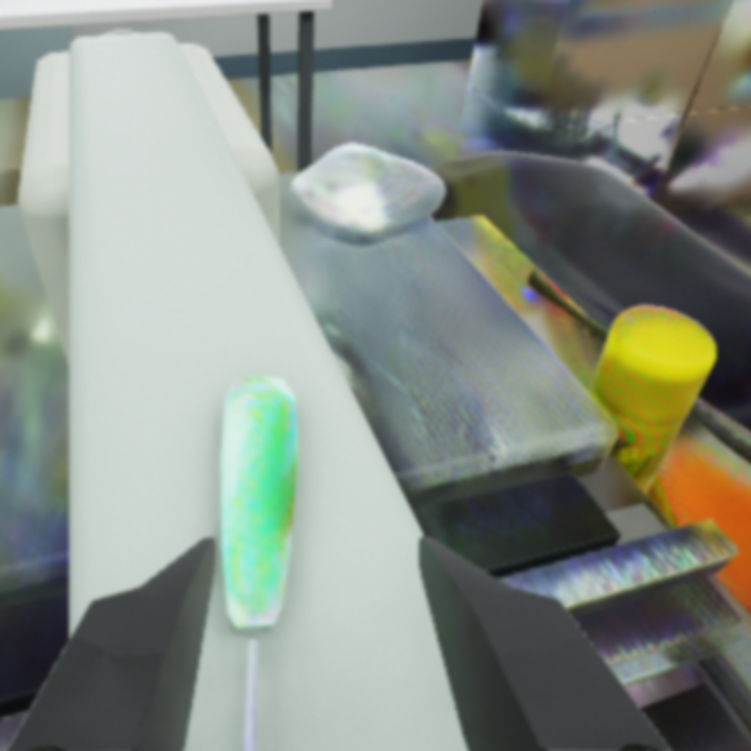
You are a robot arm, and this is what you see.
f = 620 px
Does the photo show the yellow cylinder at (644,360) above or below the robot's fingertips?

In the photo, the yellow cylinder at (644,360) is above the robot's fingertips.

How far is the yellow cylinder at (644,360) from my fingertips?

About 401 millimetres.

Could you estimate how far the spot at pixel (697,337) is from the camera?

I'd say 452 millimetres.

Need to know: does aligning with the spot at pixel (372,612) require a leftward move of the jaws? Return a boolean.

False

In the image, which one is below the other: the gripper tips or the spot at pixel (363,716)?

The spot at pixel (363,716) appears below the gripper tips in the image.

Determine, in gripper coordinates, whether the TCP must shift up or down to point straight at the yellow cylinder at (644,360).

Shift down.

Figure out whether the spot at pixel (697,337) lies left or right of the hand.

My answer: right.

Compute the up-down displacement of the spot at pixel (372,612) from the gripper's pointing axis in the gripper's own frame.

25 millimetres down in the wrist view.

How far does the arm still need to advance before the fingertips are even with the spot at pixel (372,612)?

19 millimetres along the approach axis.

